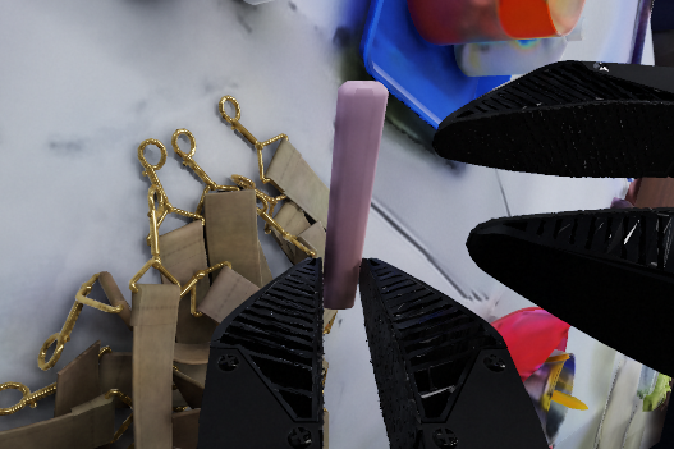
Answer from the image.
<question>Would a move to the left bring the gripper in line with the brown strap seen at <154, 306>?
[1] No [2] Yes</question>
<answer>2</answer>
<question>From the fingertips, how far forward (along the gripper axis) is the brown strap seen at <154, 306>?
[1] 204mm [2] 121mm [3] 345mm [4] 71mm</question>
<answer>4</answer>
